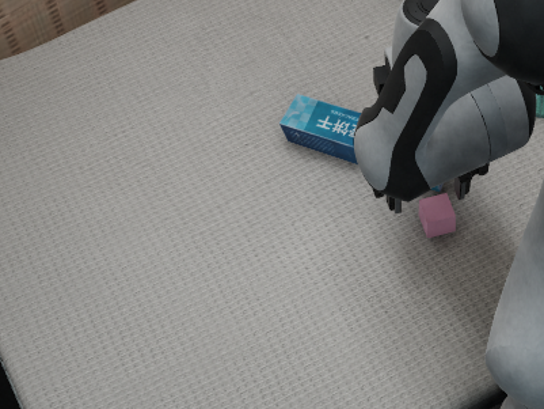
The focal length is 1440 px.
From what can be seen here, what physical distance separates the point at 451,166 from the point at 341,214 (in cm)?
38.8

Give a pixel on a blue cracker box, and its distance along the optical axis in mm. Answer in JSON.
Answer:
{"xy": [318, 118], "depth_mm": 1781}

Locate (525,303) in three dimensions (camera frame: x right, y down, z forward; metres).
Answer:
(0.210, 0.082, 1.188)

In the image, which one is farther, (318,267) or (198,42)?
(198,42)

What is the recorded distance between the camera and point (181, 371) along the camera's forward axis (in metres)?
1.656

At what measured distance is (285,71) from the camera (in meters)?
1.883

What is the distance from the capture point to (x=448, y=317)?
165.5 centimetres

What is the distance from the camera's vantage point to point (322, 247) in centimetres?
172.6

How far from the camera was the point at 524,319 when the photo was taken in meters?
1.189

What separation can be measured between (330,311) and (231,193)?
0.697ft

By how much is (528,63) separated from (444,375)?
0.680 metres

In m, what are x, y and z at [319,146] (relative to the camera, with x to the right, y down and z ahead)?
(0.059, -0.073, 1.790)

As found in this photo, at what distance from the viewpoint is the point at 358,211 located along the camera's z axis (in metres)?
1.749

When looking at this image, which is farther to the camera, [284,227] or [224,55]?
[224,55]

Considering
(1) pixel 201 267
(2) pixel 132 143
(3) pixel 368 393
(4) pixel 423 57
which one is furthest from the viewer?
(2) pixel 132 143

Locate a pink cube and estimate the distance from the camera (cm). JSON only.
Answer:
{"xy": [432, 220], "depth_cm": 168.9}

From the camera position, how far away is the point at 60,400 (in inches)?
65.09

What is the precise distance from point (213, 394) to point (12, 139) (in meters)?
0.470

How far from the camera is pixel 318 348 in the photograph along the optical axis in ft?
5.419
